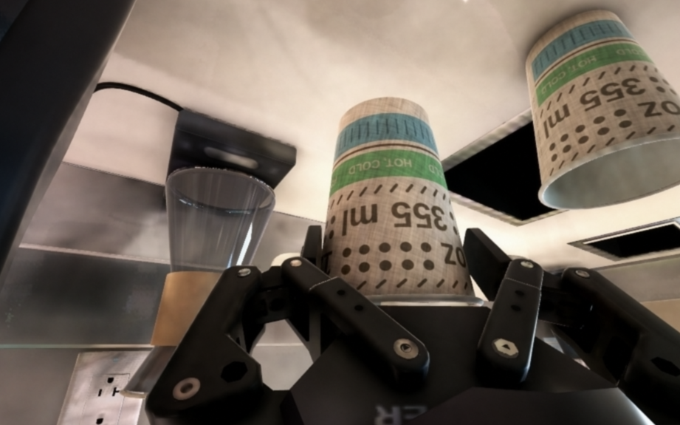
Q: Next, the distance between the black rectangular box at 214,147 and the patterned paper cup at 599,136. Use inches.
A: 12.0 in.
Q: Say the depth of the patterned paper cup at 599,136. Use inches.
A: 6.4 in.
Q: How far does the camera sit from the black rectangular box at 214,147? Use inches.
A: 12.2 in.
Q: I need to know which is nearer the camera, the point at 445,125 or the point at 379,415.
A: The point at 379,415.
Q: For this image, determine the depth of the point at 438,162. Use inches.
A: 6.5 in.
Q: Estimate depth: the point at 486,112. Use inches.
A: 11.4 in.
